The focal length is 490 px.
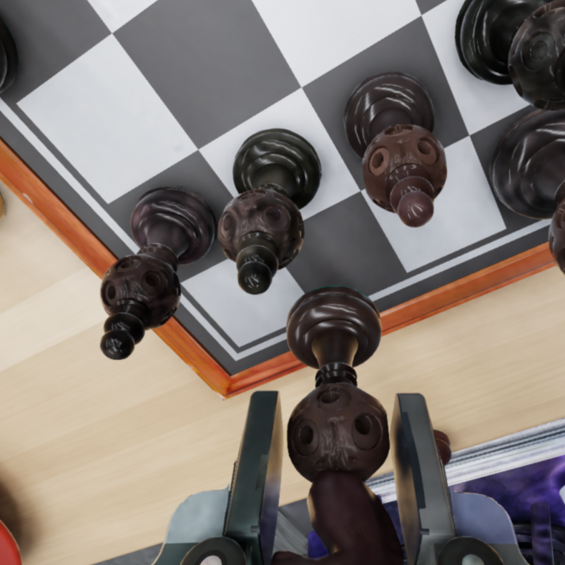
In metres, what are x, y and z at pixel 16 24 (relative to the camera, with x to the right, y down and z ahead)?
(-0.075, -0.073, 0.147)

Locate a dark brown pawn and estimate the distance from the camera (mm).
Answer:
(417, 159), 106 mm

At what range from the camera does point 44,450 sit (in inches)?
11.83

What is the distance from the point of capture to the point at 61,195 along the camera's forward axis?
17.8 centimetres

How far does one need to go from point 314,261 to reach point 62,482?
0.24 metres

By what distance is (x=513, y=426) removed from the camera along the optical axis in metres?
0.26

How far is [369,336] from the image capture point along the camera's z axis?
0.15 meters

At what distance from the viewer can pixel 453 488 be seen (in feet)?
1.50

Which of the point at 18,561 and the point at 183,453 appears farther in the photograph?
the point at 18,561

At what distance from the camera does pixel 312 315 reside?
0.480 feet

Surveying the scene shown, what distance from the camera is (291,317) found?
0.15 m

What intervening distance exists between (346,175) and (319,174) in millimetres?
12

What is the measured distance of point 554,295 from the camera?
0.21m

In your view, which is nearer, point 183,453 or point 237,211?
point 237,211

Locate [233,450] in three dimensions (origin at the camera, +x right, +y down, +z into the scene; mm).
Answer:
(-28, 99, 290)

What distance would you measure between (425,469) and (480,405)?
6.91 inches

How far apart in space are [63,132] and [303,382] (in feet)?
0.51

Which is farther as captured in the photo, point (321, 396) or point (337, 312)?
point (337, 312)
